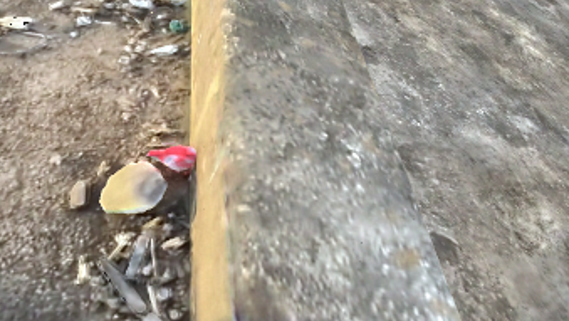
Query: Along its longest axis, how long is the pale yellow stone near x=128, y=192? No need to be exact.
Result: about 11cm
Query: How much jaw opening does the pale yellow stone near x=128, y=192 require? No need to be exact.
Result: about 8cm
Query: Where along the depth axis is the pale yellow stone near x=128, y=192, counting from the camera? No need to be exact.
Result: about 79cm
